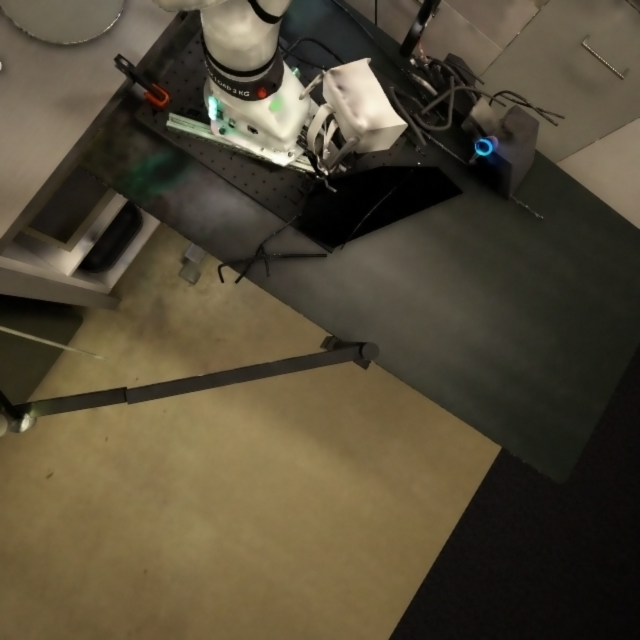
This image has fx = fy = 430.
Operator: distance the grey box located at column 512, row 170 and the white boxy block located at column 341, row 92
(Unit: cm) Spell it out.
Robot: thirty-nine centimetres
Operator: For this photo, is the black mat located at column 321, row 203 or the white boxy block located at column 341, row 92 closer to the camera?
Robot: the white boxy block
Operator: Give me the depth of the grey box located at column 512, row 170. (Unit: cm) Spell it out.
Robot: eighty-five centimetres
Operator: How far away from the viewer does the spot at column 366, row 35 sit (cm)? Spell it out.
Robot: ninety-one centimetres
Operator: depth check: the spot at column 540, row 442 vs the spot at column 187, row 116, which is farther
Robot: the spot at column 540, row 442
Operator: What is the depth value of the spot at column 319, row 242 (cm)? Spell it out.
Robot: eighty-six centimetres
